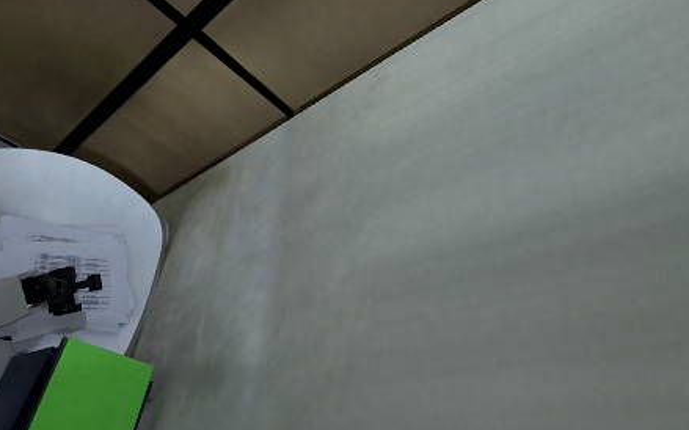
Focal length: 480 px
[request] Using depth, how far is the spot at pixel (32,383) from the spot at pixel (76,262)? Roughly is fine.
[reply] Around 43 cm.
[request] Of the spot at pixel (145,207) and the spot at pixel (76,262), which sits deeper in the scene?
[reply] The spot at pixel (145,207).
[request] I'd like the distance from the camera to the spot at pixel (43,209). Roughly is fine.
[reply] Around 132 cm.
[request] Give me the range from the camera to the spot at pixel (143,275). Roughly is fine.
[reply] Around 149 cm.
[request] What's the distance from my viewpoint to the spot at pixel (32,383)? Roughly is fine.
[reply] Around 97 cm.
[request] Next, the distance between the spot at pixel (143,275) and the spot at pixel (10,174). Roughly is fine.
[reply] Around 47 cm.
[request] How far off is the spot at pixel (10,174) from whoever took this picture? Roughly is fine.
[reply] Around 127 cm.
[request] how far away is the spot at pixel (66,294) from the camera in this shot
Roughly is fine.
[reply] Around 118 cm.
